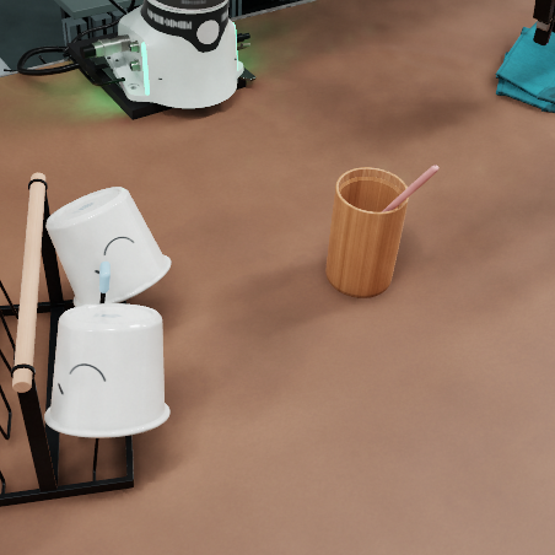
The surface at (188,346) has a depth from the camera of 87.3 centimeters.
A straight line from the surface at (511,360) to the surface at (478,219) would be 23.6 centimeters long.
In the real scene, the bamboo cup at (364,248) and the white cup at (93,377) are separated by 33.8 centimeters, point to point.
